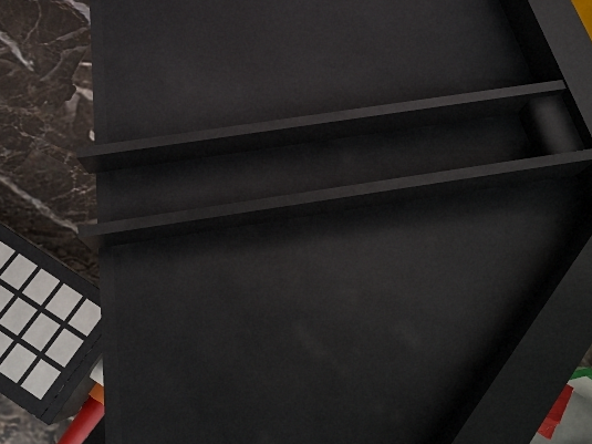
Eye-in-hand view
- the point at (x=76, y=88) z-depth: 255 millimeters.
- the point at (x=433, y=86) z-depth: 79 millimeters.
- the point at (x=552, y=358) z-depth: 58 millimeters.
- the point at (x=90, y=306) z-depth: 179 millimeters.
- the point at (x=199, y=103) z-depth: 76 millimeters.
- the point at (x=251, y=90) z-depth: 77 millimeters.
